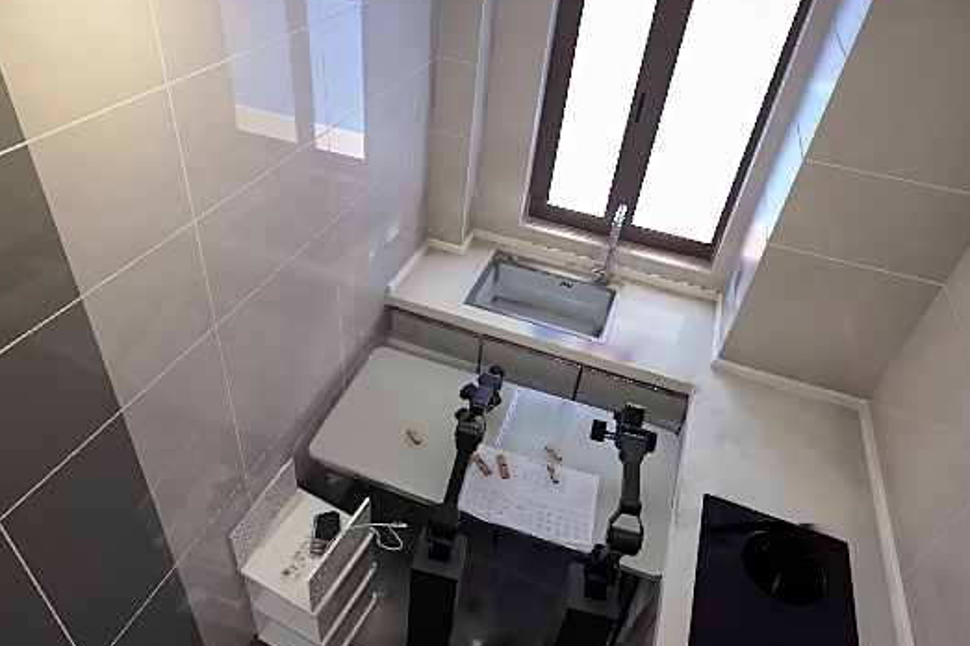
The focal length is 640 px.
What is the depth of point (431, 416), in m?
2.318
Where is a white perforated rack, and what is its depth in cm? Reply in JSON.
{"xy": [290, 561], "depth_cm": 208.4}
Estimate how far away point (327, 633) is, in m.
2.120
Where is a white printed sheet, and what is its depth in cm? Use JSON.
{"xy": [525, 507], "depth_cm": 204.6}
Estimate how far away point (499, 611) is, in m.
2.477
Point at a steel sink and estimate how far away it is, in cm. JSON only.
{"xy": [522, 288], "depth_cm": 297.9}
